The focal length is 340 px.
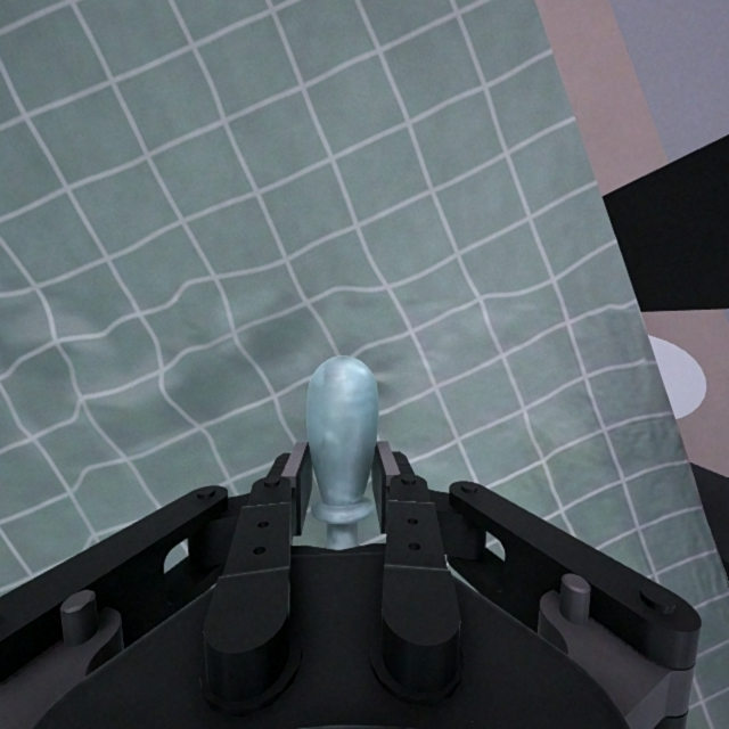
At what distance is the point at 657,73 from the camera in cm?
86.6

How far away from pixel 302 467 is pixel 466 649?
78 millimetres

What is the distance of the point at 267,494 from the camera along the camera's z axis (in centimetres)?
10.1

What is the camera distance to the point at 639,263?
365mm

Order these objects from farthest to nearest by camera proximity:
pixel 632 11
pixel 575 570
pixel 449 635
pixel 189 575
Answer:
pixel 632 11
pixel 189 575
pixel 575 570
pixel 449 635

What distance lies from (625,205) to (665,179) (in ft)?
0.154

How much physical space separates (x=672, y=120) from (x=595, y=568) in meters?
1.306

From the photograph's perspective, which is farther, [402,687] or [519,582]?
[519,582]

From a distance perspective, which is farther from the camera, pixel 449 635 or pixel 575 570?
pixel 575 570

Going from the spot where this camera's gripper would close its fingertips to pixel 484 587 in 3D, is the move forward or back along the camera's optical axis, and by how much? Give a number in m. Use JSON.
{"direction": "back", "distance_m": 0.054}

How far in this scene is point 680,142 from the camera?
891 millimetres

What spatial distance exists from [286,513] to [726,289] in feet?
1.360

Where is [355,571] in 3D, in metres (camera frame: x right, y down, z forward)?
(-0.002, 0.044, 0.071)

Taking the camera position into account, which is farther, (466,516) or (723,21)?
(723,21)

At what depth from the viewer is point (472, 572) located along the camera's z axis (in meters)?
0.097

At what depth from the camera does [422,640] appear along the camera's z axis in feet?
0.154

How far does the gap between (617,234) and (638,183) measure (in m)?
0.058

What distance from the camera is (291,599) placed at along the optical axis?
6.4 cm

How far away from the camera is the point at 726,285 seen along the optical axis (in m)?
0.296

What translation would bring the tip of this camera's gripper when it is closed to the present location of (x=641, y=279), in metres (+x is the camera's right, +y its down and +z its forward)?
(0.316, -0.139, 0.224)

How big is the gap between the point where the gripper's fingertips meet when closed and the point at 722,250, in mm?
373

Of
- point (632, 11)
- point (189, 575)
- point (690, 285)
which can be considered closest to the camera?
point (189, 575)

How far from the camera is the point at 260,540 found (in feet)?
0.236

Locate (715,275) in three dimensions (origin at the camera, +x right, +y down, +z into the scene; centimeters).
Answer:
(31.3, -8.0, 30.0)

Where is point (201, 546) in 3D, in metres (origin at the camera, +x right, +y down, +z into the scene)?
(-0.047, 0.052, 0.096)

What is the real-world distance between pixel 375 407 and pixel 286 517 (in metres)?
0.068

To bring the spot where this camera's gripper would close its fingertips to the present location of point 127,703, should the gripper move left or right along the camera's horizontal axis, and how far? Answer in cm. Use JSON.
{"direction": "left", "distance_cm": 2.3}
